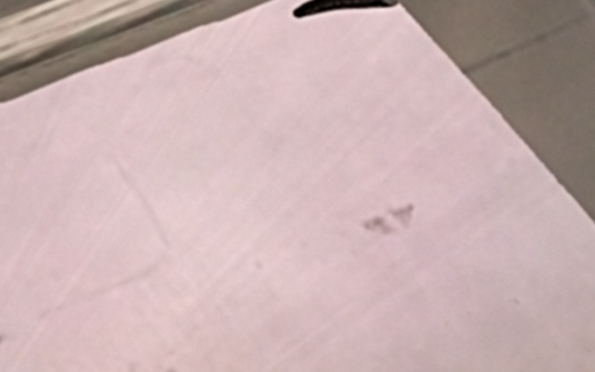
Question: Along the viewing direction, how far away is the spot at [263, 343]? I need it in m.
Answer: About 1.17 meters from the camera.

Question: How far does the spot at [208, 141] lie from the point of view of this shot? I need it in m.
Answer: Around 1.30 meters.

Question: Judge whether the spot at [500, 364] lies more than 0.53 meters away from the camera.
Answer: Yes.

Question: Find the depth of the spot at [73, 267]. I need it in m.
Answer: Its depth is about 1.21 meters.

